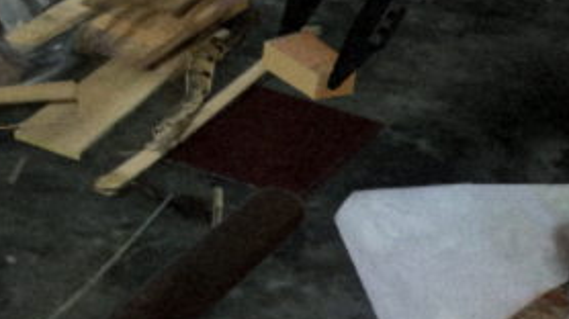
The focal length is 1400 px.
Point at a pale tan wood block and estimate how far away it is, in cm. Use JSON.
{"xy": [301, 50], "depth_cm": 81.2}
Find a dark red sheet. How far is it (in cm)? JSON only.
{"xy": [258, 144], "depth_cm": 89.0}
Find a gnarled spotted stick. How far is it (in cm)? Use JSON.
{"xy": [213, 39], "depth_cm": 96.4}
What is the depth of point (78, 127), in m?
0.884
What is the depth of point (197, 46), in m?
0.961
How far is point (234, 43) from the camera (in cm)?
98.4
